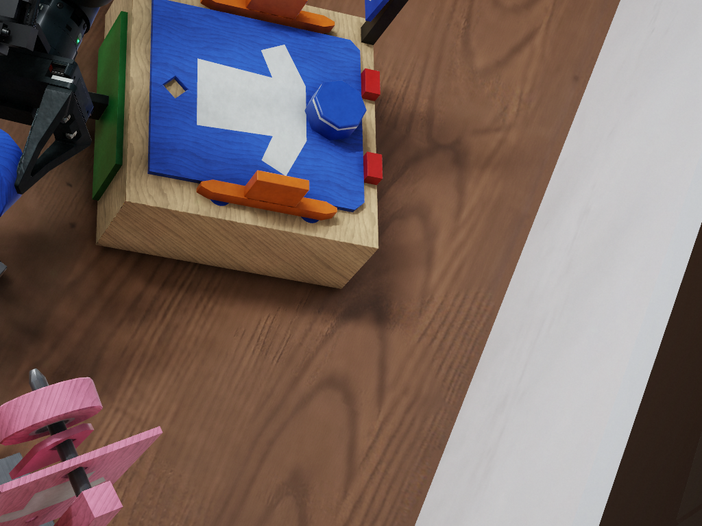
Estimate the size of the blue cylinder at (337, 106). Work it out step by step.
True span ≈ 4.9 cm
Edge pixels: (320, 134), (351, 86)
Apparent span = √((351 − 320)² + (134 − 86)²) = 57 px
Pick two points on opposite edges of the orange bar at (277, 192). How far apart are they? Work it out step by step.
True span ≈ 10.4 cm
Edge pixels: (209, 180), (328, 202)
Apparent span = √((328 − 209)² + (202 − 180)²) = 121 px
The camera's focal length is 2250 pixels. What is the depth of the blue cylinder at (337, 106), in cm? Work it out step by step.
Distance = focal length × true span ÷ apparent span = 2250 × 4.9 ÷ 57 = 193.4 cm
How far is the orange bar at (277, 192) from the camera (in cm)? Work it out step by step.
Distance = focal length × true span ÷ apparent span = 2250 × 10.4 ÷ 121 = 193.4 cm
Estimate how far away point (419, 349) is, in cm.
195.1
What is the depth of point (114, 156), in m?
1.835
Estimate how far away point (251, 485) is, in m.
1.826
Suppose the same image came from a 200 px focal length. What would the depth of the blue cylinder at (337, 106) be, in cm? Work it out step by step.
Distance = focal length × true span ÷ apparent span = 200 × 4.9 ÷ 57 = 17.2 cm
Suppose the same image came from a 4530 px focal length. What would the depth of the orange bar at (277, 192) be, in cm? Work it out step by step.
Distance = focal length × true span ÷ apparent span = 4530 × 10.4 ÷ 121 = 389.4 cm
